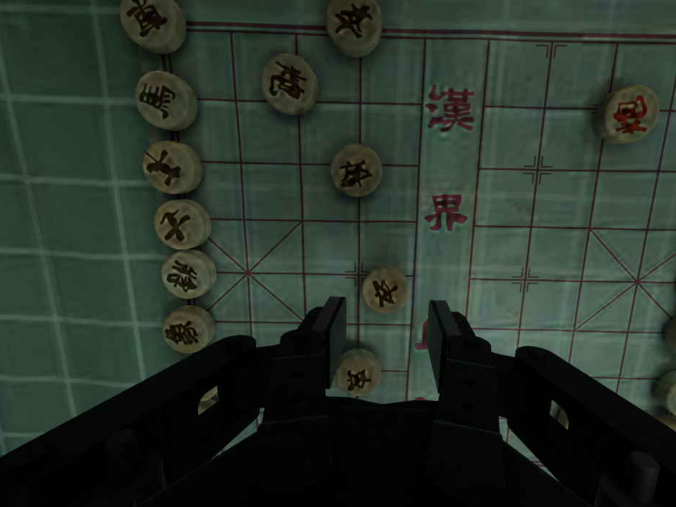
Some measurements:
[request] Pixel <209, 435> from the xiangqi soldier seen at <350, 16>, distance, in centimetres? Leave out the unit.
[reply] 16.6
[request] Checking: how far is pixel <659, 406> from my camera right now, in centimetres? Leave out the unit.
[reply] 18.0
[request] Tell me the distance from the viewpoint to the xiangqi soldier seen at <350, 16>. Use centimetres. Leave out the unit.
[reply] 15.3
